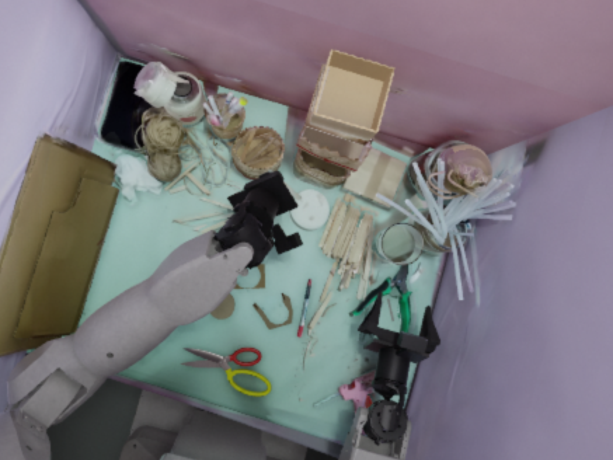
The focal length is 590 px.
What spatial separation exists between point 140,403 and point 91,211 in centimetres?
76.3

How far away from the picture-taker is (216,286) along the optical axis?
0.870 m

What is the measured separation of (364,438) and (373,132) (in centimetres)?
54.0

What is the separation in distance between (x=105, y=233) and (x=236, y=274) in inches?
17.99

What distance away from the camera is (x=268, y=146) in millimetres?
1228

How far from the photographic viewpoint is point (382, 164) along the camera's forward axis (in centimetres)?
123.4

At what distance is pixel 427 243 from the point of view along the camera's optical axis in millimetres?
1159

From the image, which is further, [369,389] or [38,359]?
[369,389]

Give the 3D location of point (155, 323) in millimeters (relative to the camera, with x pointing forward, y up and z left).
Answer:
(896, -140, 228)

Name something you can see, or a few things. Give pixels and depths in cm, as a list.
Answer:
- large brown cardboard board [77, 160]: 105.4 cm
- light tan box [354, 83]: 90.2 cm
- white tissue [129, 181]: 119.7 cm
- brown cardboard sheet [75, 246]: 111.0 cm

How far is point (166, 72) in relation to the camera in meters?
1.050

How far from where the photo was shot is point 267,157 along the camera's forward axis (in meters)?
1.172

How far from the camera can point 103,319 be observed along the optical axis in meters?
0.912

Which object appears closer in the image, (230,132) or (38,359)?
(38,359)

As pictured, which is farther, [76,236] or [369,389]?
[369,389]

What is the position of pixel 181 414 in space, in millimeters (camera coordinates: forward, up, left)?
(1689, -521, 353)

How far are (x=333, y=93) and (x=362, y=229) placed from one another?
394 millimetres

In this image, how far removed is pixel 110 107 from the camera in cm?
117.9
